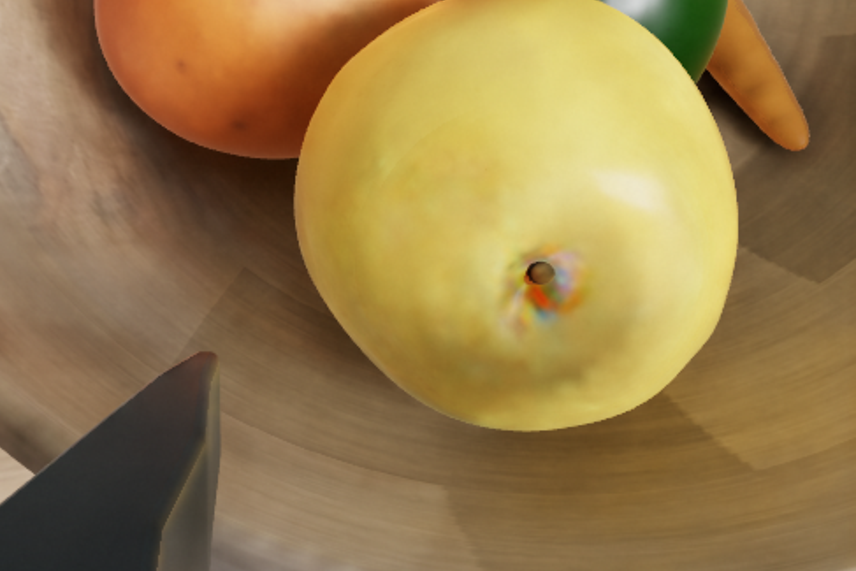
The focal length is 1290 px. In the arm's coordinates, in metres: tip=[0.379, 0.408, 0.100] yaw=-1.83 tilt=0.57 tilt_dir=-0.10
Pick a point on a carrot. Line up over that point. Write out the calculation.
Carrot: pixel (784, 118)
Spot straight below the gripper: (525, 479)
Error right in the picture ≈ 0.064 m
Error up in the picture ≈ 0.082 m
Picture right, in the arm's axes = (cos(yaw), sin(yaw)) = (cos(-1.83), sin(-1.83)) = (-0.256, -0.967)
Picture up, in the arm's axes = (-sin(yaw), cos(yaw)) = (0.967, -0.256)
Move = error right × picture right + error up × picture up = 0.064 × (-0.256, -0.967) + 0.082 × (0.967, -0.256) = (0.063, -0.083) m
Target = tip + move = (0.379, 0.408) + (0.063, -0.083) = (0.442, 0.325) m
Length of the move = √(0.063² + (-0.083)²) = 0.104 m
Already lined up (within 0.02 m)? 0.104 ≥ 0.02, so no
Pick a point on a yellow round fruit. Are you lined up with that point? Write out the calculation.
Yellow round fruit: pixel (501, 130)
Spot straight below the gripper: (525, 479)
Error right in the picture ≈ -0.002 m
Error up in the picture ≈ 0.044 m
Picture right, in the arm's axes = (cos(yaw), sin(yaw)) = (cos(-1.83), sin(-1.83)) = (-0.256, -0.967)
Picture up, in the arm's axes = (-sin(yaw), cos(yaw)) = (0.967, -0.256)
Move = error right × picture right + error up × picture up = -0.002 × (-0.256, -0.967) + 0.044 × (0.967, -0.256) = (0.043, -0.009) m
Target = tip + move = (0.379, 0.408) + (0.043, -0.009) = (0.422, 0.399) m
Length of the move = √(0.043² + (-0.009)²) = 0.044 m
Lined up (within 0.02 m)? 0.044 ≥ 0.02, so no
